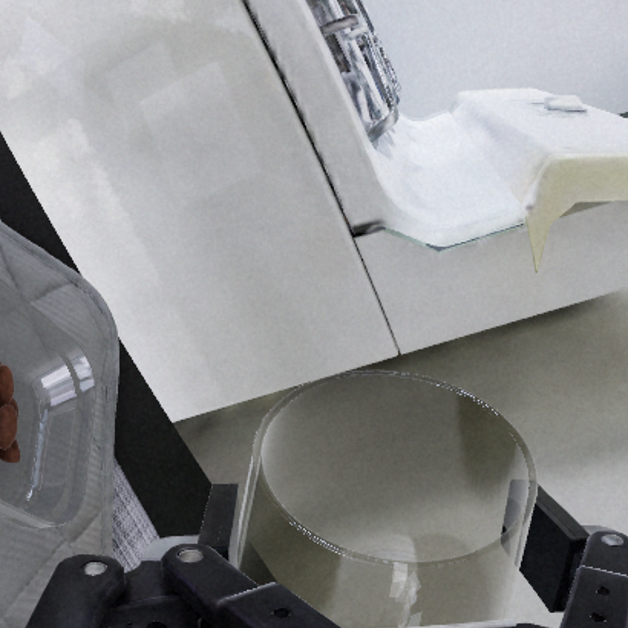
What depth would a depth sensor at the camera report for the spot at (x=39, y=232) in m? around 0.320 m
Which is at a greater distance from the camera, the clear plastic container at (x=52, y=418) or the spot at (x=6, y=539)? the clear plastic container at (x=52, y=418)
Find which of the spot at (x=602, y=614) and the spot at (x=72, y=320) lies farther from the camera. the spot at (x=72, y=320)
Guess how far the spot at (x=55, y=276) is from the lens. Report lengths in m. around 0.305 m
